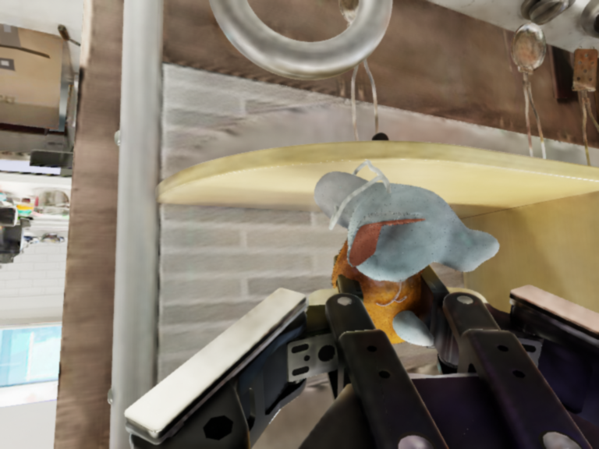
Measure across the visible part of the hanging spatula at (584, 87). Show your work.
True size ~ 11.9 cm
Edge pixels: (584, 49), (585, 155)
Size in pixels = sqrt((585 - 584)**2 + (155 - 49)**2) = 106 px
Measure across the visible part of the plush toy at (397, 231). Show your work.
True size ~ 4.1 cm
Edge pixels: (359, 283), (430, 189)
Size in pixels = sqrt((430 - 359)**2 + (283 - 189)**2) = 118 px
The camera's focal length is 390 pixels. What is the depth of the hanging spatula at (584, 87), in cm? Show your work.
Distance from the camera = focal length * true size / size in pixels = 390 * 11.9 / 106 = 43.8 cm
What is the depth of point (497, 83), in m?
0.458
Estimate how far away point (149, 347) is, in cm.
23.5
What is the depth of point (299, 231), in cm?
29.5
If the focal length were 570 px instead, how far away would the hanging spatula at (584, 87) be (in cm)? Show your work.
Distance from the camera = focal length * true size / size in pixels = 570 * 11.9 / 106 = 64.0 cm
